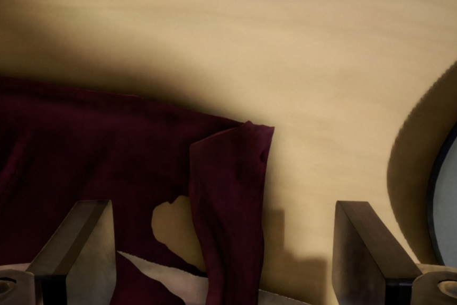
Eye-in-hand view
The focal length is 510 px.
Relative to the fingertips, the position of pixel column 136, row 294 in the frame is lower.
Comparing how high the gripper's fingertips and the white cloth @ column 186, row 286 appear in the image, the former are higher.
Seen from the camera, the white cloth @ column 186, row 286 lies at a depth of 0.167 metres.
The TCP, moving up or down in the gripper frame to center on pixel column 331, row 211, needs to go 0.010 metres down.
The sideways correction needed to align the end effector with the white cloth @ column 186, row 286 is 0.011 metres left.
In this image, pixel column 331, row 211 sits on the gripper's right.
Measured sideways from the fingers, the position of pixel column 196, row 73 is 0.007 metres left.
